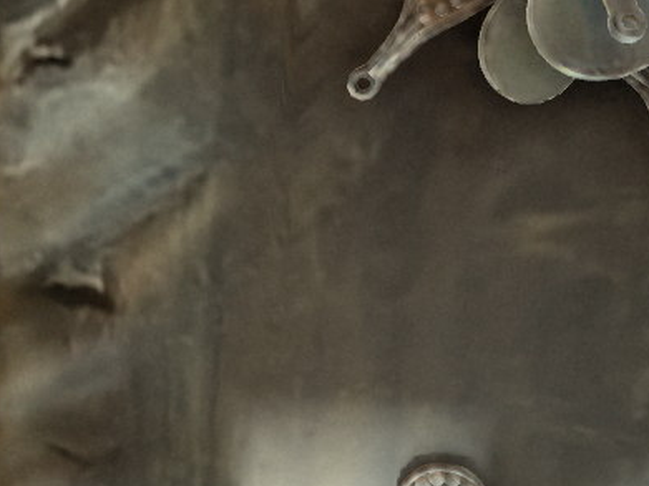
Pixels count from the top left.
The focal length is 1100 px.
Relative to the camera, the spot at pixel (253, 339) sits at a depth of 4.7 inches.
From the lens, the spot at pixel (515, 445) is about 4.7 inches away.
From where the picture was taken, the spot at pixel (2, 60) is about 4.7 inches away.
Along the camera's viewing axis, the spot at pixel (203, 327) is 4.7 inches out.
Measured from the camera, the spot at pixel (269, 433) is 4.8 inches away.
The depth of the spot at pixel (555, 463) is 4.7 inches.
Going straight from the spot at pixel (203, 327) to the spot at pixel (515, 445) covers 1.4 inches.
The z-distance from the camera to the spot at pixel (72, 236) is 4.8 inches.
